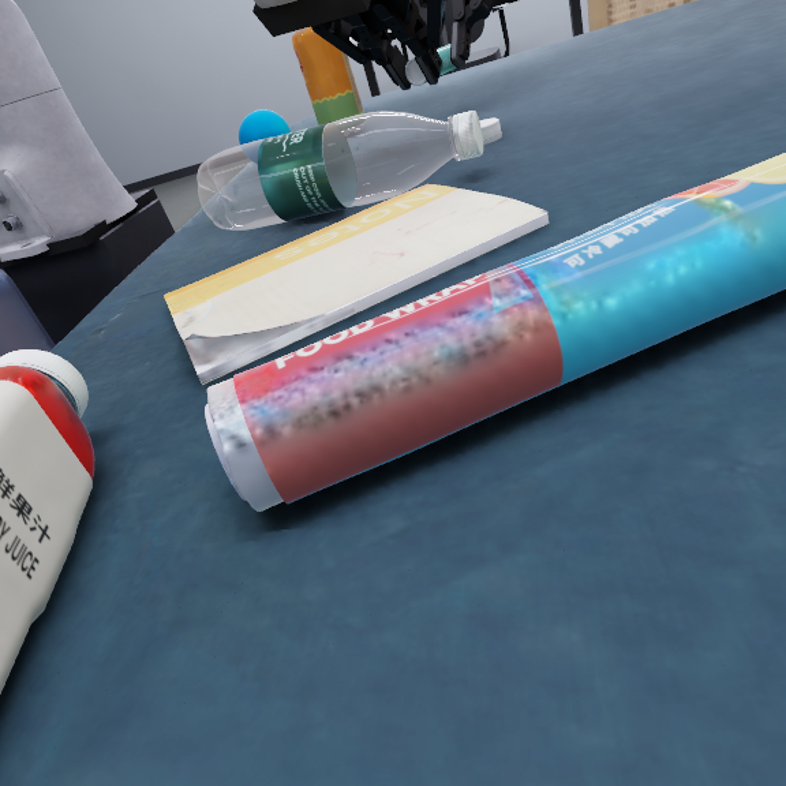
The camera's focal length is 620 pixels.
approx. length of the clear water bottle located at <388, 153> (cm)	20.9
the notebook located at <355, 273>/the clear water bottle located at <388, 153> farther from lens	clear water bottle
